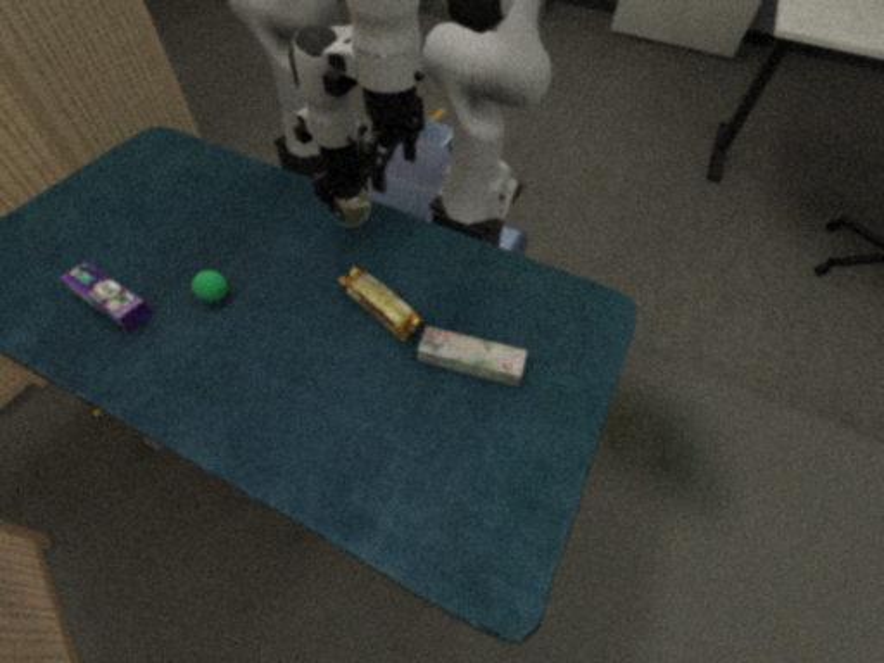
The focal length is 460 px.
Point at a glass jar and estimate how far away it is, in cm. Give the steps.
Position in the image: (359, 213)
Edge pixels: (333, 215), (370, 204)
Span in the image = √((370 − 333)² + (215 − 204)²) = 39 px
Actual span ≈ 9.0 cm
Depth = focal length × actual span / span in the image = 460 × 9.0 / 39 = 106.2 cm
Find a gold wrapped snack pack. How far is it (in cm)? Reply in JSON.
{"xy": [378, 294], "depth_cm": 94.1}
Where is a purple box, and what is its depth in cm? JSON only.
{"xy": [107, 289], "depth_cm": 90.2}
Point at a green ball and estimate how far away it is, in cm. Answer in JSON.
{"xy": [208, 290], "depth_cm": 90.7}
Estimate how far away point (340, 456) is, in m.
0.769
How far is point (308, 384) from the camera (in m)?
0.847
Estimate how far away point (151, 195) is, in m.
1.138
